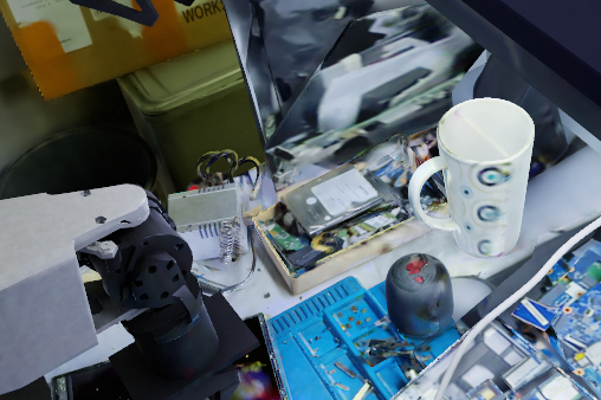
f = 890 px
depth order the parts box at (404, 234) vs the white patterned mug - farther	the parts box
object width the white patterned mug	107 mm
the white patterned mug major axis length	155 mm
